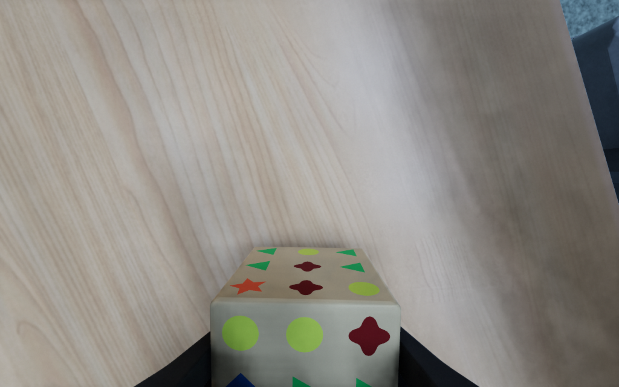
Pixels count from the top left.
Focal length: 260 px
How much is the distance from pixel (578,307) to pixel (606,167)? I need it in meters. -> Roughly 0.081 metres.
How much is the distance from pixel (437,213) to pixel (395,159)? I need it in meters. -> Roughly 0.039 metres.
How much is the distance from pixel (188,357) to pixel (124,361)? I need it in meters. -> Roughly 0.127 metres.
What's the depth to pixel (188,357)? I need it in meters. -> 0.071 metres, roughly.
